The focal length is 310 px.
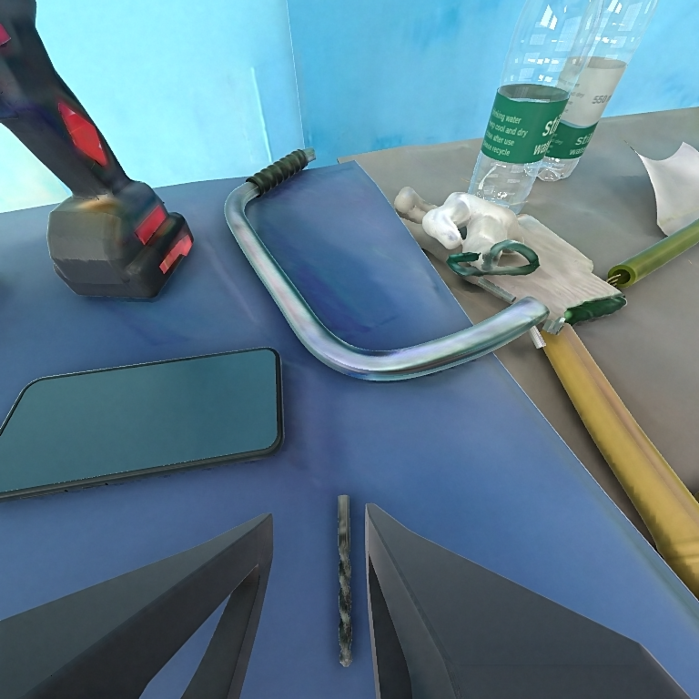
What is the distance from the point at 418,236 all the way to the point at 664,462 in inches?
9.83

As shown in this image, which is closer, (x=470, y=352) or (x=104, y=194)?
(x=470, y=352)

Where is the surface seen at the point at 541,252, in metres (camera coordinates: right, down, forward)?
(0.182, -0.092, 0.297)

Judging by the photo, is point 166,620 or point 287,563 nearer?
point 166,620

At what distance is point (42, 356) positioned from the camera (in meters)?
0.228

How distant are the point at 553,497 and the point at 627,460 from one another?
0.049m

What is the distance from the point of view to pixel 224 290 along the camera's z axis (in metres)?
0.270

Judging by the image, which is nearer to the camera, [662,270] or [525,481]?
[525,481]

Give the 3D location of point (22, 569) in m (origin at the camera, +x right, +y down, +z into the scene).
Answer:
(-0.154, 0.104, 0.148)

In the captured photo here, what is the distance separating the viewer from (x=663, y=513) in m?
0.152

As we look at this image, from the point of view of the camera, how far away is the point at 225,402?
19.1 cm

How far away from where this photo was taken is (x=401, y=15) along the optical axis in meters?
0.725

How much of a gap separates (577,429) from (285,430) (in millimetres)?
184

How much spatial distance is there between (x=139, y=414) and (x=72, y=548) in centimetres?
6.8

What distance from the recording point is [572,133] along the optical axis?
1.202 feet

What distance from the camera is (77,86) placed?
0.686 meters

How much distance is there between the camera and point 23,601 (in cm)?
14.1

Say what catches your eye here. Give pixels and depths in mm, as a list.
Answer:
- clear water bottle (543, 71): 247 mm
- cordless drill (128, 229): 234 mm
- long green bamboo pole (638, 263): 269 mm
- crumpled white glove (490, 242): 251 mm
- phone (238, 399): 192 mm
